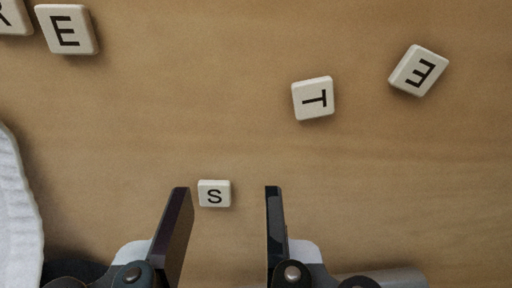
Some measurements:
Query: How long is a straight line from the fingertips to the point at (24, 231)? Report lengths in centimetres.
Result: Roughly 13.1 centimetres.
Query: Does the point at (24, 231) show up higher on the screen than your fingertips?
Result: No.
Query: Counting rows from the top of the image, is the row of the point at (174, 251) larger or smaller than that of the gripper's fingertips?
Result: The row number is larger for the point at (174, 251).
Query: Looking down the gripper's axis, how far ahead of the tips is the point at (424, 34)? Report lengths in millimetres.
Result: 31 millimetres more.
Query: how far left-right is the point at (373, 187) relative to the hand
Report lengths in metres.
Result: 0.084 metres right to line up with the point at (373, 187).
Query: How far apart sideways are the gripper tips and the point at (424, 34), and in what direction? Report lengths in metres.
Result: 0.085 metres right, more or less.
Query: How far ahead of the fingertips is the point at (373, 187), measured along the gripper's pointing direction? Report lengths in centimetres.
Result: It's 2.9 centimetres.
